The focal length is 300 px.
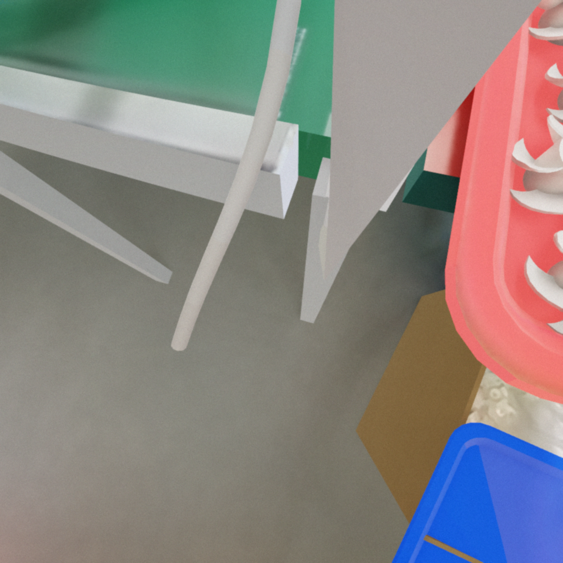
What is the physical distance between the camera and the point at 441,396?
1.574 feet

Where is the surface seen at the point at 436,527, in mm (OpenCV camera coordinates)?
(187, 296, 360)

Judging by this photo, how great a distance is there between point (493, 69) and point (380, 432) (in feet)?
2.06

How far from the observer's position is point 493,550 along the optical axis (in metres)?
0.35

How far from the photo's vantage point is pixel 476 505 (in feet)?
1.17

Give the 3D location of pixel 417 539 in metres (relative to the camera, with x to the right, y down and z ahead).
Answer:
(0.157, 0.299, 0.347)

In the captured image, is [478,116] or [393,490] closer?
[478,116]

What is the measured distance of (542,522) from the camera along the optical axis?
0.35 meters

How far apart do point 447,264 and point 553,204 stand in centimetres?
5.6

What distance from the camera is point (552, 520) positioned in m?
0.35

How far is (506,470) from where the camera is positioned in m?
0.36

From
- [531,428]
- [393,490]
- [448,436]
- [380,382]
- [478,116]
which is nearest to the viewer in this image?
[478,116]

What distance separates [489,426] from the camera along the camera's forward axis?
1.152 feet

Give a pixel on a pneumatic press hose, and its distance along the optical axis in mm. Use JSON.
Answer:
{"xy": [262, 120], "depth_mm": 109}

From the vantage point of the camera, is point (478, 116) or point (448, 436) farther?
point (448, 436)

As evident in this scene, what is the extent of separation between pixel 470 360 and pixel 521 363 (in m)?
0.44

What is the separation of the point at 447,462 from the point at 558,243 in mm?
344

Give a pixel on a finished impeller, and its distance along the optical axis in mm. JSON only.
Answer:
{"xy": [548, 200], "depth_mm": 123}

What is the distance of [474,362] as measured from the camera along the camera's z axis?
0.45 meters
